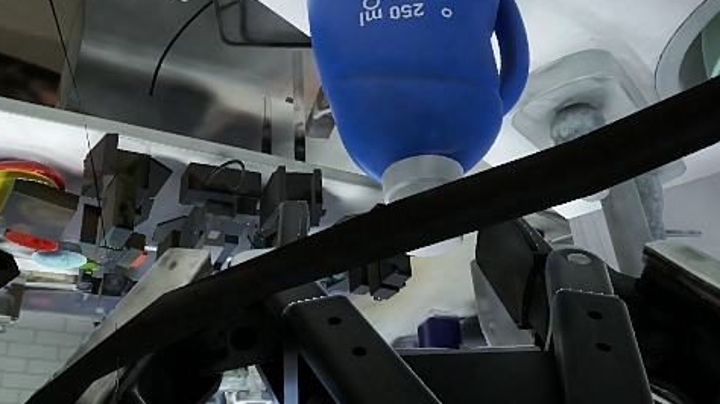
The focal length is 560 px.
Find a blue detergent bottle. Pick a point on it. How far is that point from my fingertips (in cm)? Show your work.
Where the fingertips would meet: at (390, 221), depth ≈ 17.3 cm
Blue detergent bottle: at (415, 55), depth ≈ 17.1 cm
Ahead = object depth − fingertip depth = 17.1 − 17.3 = -0.2 cm
Right of the fingertips ≈ 0.8 cm
Down from the fingertips ≈ -5.0 cm
Distance = √(ahead² + right² + down²) = √((-0.2)² + 0.8² + (-5.0)²) = 5.1 cm
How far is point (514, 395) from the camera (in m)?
0.088
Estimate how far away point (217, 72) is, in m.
1.584
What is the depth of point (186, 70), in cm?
157.4
